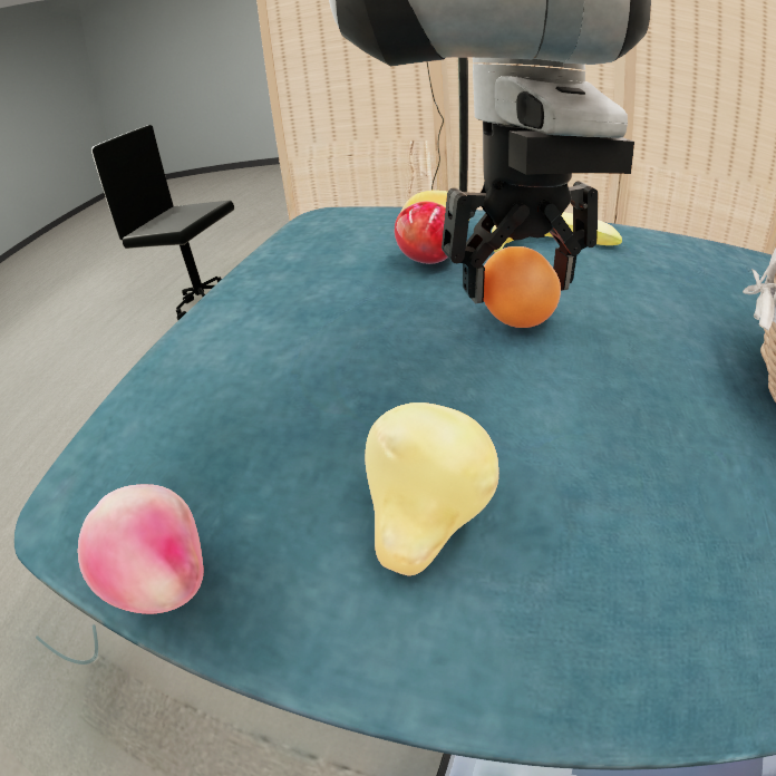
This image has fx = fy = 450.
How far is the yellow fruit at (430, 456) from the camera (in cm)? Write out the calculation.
Physical size ~ 7.8 cm
Opposite edges: (424, 402), (441, 547)
Size in pixels = sqrt((441 - 424)**2 + (547 - 402)**2) = 146 px
Depth = focal length * physical size / size in pixels = 450 * 7.8 / 146 = 24.0 cm
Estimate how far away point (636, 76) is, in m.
0.82
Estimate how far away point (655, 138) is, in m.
0.90
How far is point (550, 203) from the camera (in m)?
0.33
